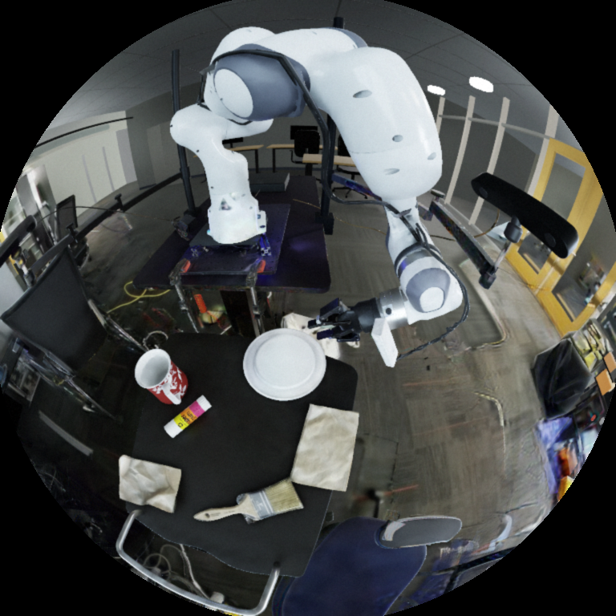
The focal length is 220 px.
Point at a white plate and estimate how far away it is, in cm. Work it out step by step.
Location: (270, 361)
Edges: (243, 364), (326, 364)
Size in the image = 326 - 243 = 83 px
Physical size: about 19.3 cm
Distance = focal length * physical size / size in the image = 220 * 19.3 / 83 = 51.2 cm
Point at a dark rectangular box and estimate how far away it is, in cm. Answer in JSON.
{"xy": [273, 182], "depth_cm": 99.7}
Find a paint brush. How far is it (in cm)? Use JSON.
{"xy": [265, 503], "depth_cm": 27.2}
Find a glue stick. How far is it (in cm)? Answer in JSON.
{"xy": [199, 407], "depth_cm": 37.7}
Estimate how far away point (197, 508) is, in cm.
25.2
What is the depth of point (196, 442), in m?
0.35
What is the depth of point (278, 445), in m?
0.36
